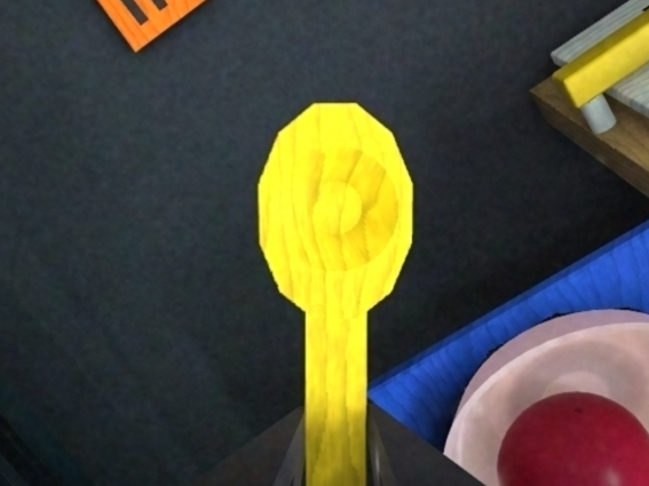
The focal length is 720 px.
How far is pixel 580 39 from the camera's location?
29.3cm

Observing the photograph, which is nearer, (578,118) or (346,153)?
(346,153)

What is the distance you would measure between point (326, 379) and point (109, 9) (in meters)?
0.201

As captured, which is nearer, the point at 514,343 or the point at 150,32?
the point at 514,343

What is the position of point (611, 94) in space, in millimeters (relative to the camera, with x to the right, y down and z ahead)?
(101, -53, 249)

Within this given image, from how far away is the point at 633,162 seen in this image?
0.746ft

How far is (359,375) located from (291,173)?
48 millimetres

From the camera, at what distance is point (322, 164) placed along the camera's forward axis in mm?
159

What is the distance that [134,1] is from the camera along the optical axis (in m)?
0.291

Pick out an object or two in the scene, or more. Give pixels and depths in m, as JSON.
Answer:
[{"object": "red ball", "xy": [556, 461], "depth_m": 0.210}, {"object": "spoon", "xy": [308, 237], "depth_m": 0.161}]

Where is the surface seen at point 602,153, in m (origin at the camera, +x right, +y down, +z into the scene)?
(0.103, -0.033, 0.261)

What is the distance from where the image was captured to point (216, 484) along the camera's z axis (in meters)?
0.130

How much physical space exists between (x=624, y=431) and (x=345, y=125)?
5.24 inches

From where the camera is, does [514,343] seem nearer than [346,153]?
No

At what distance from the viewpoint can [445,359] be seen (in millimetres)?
224

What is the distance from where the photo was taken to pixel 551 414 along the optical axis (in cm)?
22.0

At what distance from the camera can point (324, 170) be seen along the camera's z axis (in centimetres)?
16.0
